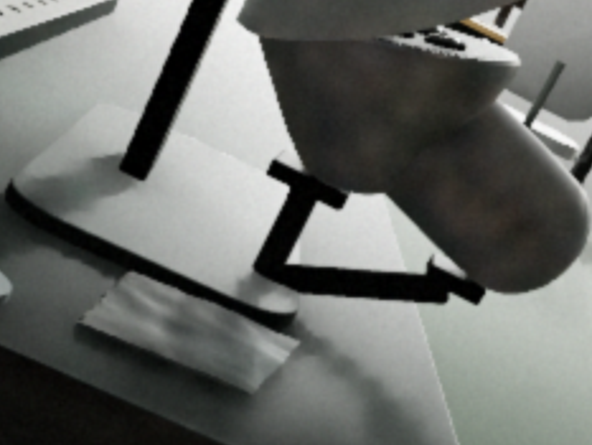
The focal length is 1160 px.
1. How far does the camera sit from the flat grey packet at <219, 329> in inches? Round it. Just the number.
10
2. What is the depth value of the stand at <252, 268> in inches? Round it. Just the number.
12
3. The spot at pixel <212, 113> vs the spot at pixel <262, 24>: is the first one nearer the camera? (yes/no)
No.
4. What distance is the spot at pixel <171, 291> from the camera at in inches? Round it. Just the number.
11
5. Distance from camera to the spot at pixel <171, 403>: does it exceed 21 inches? (yes/no)
No.
